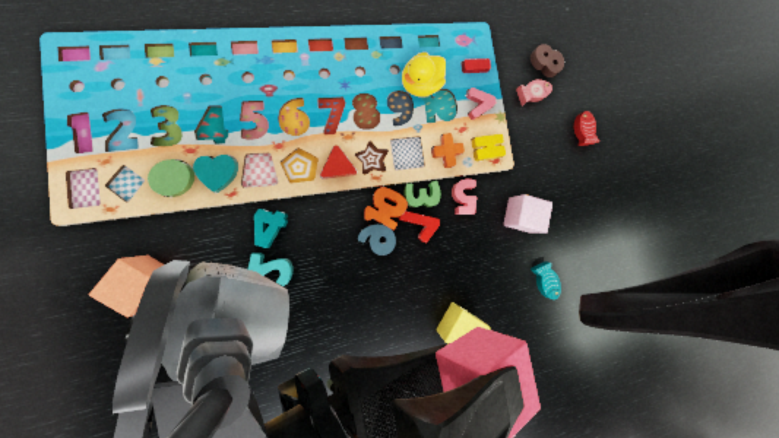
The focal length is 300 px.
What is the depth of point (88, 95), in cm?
27.5
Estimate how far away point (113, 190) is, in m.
0.275
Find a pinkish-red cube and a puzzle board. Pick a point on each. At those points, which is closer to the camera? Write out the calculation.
Pinkish-red cube: at (478, 351), depth ≈ 15.3 cm
Puzzle board: at (186, 83), depth ≈ 29.1 cm
Depths: 15.3 < 29.1
Closer to the camera: pinkish-red cube
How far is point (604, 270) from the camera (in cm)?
35.7
